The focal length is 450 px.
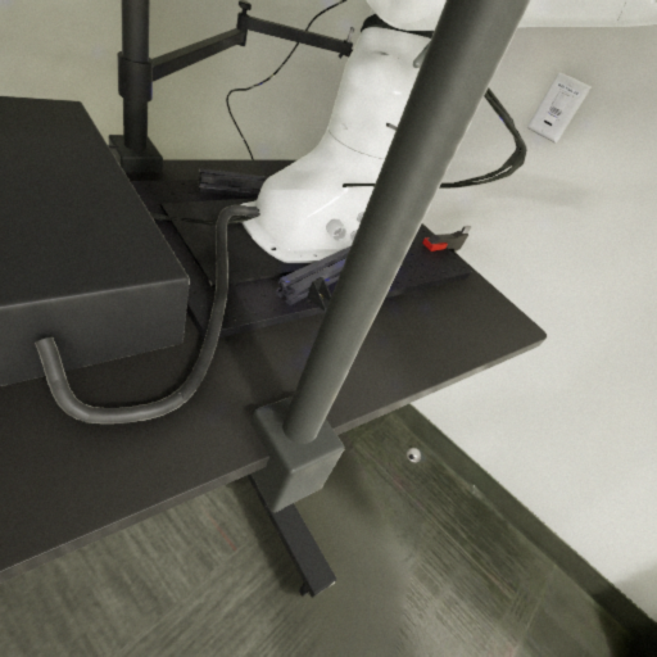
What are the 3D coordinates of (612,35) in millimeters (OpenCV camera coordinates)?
(549, -566, 874)

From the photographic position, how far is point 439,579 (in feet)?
4.19

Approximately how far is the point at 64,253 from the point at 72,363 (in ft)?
0.32

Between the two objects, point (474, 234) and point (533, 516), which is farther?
point (533, 516)

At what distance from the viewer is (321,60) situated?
1.32 metres

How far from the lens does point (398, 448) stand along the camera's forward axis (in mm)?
1557

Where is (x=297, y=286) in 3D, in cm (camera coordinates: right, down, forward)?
(-3.7, -4.9, 52.8)

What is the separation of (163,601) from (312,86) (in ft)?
4.75

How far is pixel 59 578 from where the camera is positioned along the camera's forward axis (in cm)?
103.0

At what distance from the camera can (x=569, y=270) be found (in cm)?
108.1

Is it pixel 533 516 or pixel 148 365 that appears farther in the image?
pixel 533 516

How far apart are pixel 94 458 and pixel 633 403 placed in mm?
1183

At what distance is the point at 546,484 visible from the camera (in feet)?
4.40

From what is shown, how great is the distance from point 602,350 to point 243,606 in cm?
106.8

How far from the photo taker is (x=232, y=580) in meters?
1.13

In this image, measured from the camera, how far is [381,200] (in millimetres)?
244

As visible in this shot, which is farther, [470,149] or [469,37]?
[470,149]

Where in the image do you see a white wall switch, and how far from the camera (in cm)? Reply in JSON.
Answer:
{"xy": [562, 103], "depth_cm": 96.2}
